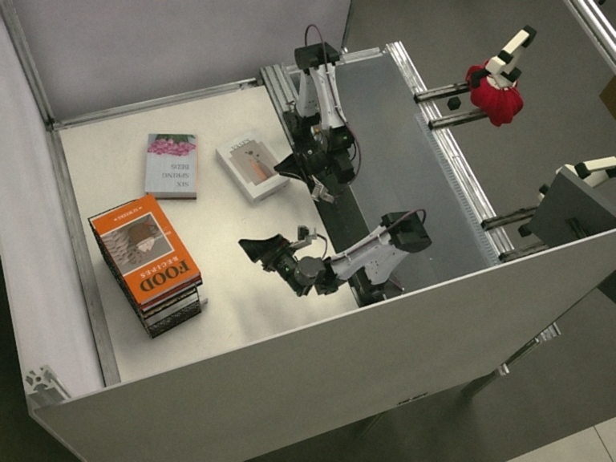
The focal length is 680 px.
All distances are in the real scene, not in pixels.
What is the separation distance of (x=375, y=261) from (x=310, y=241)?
0.198 meters

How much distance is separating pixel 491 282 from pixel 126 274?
0.971m

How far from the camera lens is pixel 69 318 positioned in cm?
152.3

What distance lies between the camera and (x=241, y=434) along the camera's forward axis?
150.3 cm

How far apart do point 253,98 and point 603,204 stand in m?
1.311

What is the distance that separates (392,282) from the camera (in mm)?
2034

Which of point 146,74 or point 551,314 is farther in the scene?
point 146,74

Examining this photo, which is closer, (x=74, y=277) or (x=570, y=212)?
(x=570, y=212)

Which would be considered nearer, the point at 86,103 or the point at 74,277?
the point at 74,277

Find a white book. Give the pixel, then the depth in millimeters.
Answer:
[256, 166], 2155 millimeters

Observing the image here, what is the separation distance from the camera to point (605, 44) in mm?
1226

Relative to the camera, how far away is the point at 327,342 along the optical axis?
1.091 meters

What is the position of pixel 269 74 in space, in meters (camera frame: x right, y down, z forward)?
(-0.138, -0.554, 2.400)

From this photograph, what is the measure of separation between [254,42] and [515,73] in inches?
34.79

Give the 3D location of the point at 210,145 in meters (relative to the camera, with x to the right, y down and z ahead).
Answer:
(-0.321, -0.282, 2.228)

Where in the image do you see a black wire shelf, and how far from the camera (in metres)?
(168,327), 1.909 metres

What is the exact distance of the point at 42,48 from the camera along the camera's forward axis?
1.993 metres

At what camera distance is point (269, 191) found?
2.140 meters

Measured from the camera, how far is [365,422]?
2.415m
